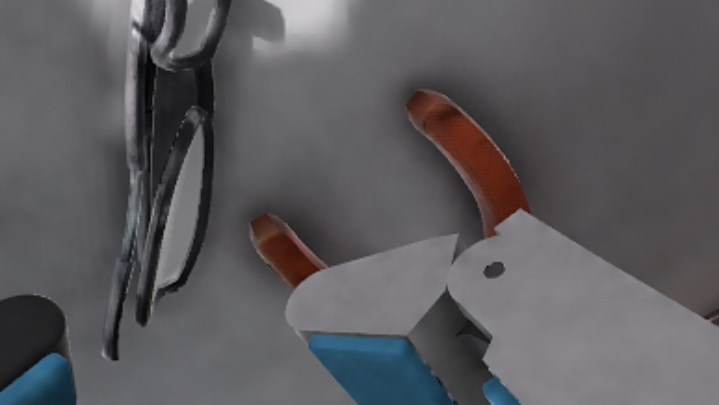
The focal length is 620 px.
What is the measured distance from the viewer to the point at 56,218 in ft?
0.503

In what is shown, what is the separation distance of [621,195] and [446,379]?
0.460 ft

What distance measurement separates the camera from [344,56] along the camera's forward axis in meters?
0.155

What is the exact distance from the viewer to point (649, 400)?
70 millimetres

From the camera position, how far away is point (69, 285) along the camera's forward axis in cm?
16.8

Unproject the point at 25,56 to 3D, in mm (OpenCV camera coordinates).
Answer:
(-75, -33, 127)

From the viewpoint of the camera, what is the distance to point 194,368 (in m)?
0.206

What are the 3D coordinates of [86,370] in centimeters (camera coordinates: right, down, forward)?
(-9.1, 5.6, 19.0)

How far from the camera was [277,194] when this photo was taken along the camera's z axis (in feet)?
0.569

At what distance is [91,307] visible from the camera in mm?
175

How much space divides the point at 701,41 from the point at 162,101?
0.145 meters

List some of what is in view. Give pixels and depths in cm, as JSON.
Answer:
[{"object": "orange pliers", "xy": [469, 138], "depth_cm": 17.0}]

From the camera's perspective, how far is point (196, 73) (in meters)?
0.140

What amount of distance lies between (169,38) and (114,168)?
0.188 ft
